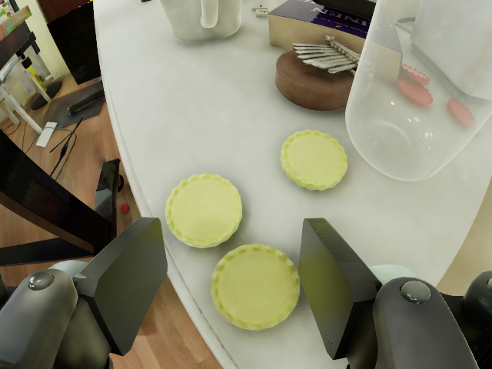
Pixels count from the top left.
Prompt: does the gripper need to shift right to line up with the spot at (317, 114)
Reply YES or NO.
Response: YES

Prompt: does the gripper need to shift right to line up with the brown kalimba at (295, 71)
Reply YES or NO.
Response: YES

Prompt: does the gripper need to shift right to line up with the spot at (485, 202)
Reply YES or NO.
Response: YES

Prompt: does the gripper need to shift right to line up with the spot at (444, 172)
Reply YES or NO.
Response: YES

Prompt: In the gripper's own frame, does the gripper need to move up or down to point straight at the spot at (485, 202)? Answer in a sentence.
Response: In the end effector's frame, pointing straight at the spot at (485, 202) requires the gripper to move down.

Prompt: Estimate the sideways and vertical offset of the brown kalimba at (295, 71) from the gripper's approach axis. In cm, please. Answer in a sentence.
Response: The sideways and vertical offset from the gripper's axis to the brown kalimba at (295, 71) is 3.3 cm right and 7.1 cm up.

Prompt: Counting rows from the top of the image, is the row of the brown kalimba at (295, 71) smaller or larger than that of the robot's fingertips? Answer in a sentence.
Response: The row number is smaller for the brown kalimba at (295, 71).

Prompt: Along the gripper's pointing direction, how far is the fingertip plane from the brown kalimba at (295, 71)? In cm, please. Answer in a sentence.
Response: Ignoring sideways offset, the brown kalimba at (295, 71) is ahead of the fingertips along the gripper's pointing direction by 6.0 cm.

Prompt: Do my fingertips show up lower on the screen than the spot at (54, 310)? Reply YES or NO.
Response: NO.

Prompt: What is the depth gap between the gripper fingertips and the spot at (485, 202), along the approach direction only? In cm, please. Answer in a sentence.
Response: Along the tool axis, the spot at (485, 202) sits beyond the tool tip by 14.5 cm.

